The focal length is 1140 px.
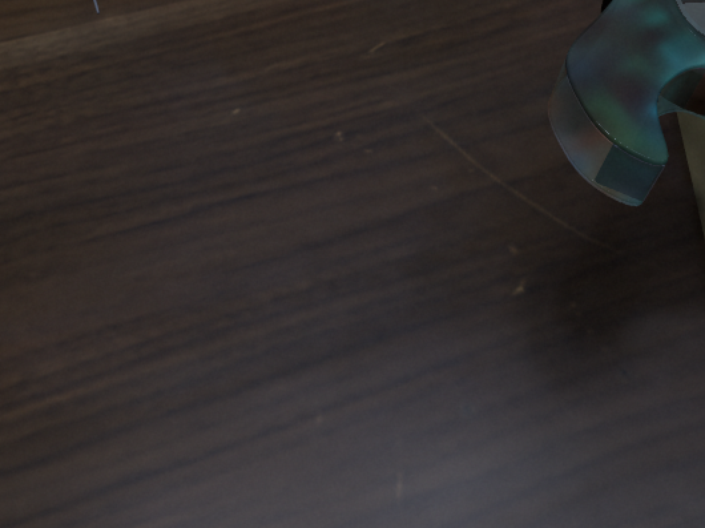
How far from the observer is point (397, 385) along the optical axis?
1.042 feet

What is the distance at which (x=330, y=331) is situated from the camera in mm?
325

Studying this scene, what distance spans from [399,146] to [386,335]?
0.205 feet

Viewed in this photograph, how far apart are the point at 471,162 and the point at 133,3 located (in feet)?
0.414

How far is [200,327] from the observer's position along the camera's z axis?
325mm

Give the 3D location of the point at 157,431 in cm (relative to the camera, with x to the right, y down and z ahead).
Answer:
(-5.2, 4.4, 31.3)

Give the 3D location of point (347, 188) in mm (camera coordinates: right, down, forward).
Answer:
(-1, -23, 344)

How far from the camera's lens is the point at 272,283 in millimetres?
331

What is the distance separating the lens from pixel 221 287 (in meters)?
0.331

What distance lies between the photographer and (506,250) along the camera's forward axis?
1.099 ft

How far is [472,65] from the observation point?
0.364 metres

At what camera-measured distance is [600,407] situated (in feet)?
1.031

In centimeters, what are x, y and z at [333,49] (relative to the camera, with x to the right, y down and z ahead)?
(-0.6, -7.0, 36.7)

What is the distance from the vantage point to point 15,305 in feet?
1.079

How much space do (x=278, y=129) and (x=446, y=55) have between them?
6.1 centimetres
